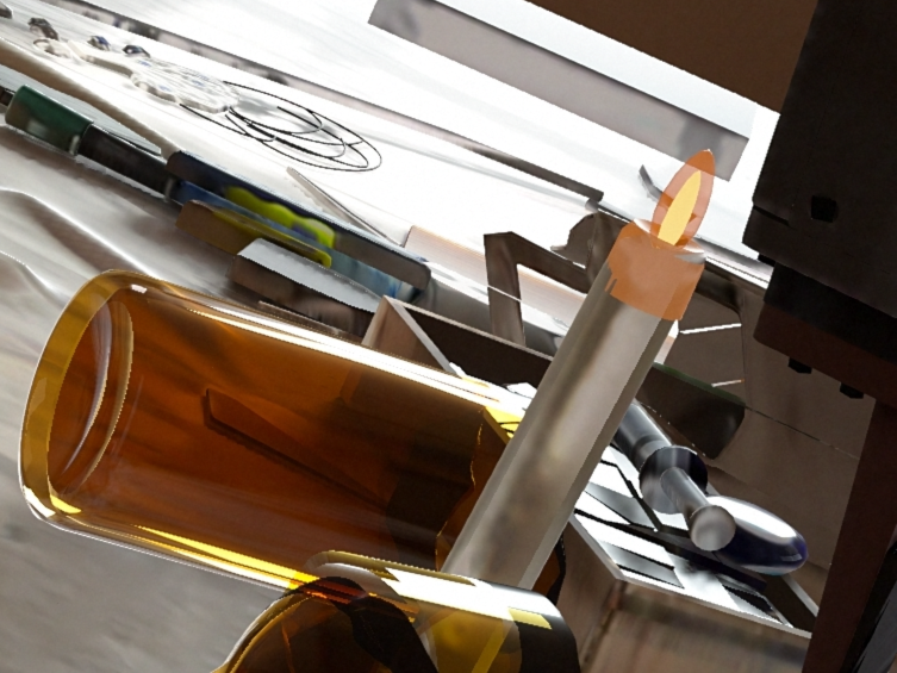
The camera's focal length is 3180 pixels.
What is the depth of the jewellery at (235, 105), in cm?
152.3
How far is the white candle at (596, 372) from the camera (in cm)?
82.2
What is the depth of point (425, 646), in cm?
83.8
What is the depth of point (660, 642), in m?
0.940
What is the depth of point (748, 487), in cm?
119.4
